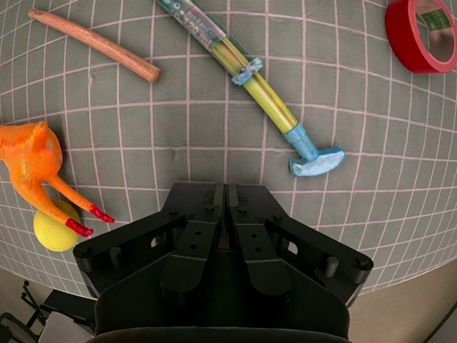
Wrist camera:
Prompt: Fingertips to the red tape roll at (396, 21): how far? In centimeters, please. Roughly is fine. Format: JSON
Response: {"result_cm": 26}

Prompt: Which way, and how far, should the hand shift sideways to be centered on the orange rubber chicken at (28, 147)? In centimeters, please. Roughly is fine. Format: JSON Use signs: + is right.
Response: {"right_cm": -21}

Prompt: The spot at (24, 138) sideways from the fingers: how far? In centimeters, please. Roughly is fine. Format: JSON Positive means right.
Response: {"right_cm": -21}

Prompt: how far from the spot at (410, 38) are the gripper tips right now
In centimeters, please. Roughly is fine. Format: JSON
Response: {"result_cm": 25}

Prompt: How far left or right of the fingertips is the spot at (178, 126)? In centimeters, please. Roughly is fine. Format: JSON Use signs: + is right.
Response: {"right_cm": -5}

